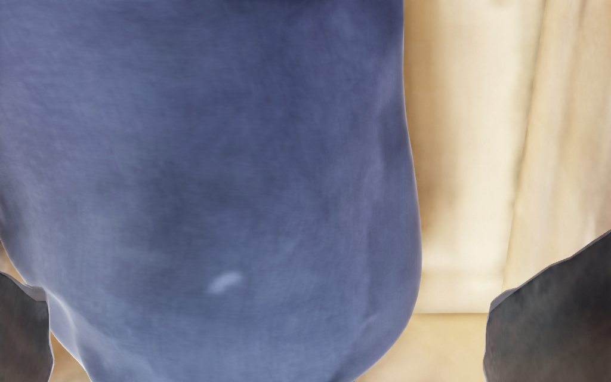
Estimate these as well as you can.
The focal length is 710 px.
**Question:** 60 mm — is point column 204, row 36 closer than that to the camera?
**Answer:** nope

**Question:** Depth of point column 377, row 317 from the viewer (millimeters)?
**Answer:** I'd say 129 mm.

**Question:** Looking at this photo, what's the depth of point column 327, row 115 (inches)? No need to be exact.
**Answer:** About 4 in.

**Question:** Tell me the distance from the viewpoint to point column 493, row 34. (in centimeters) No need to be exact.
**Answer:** Point column 493, row 34 sits about 14 cm away.

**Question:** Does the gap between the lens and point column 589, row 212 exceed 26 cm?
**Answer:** nope

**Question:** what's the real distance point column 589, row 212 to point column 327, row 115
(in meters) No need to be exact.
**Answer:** Approximately 0.05 m.

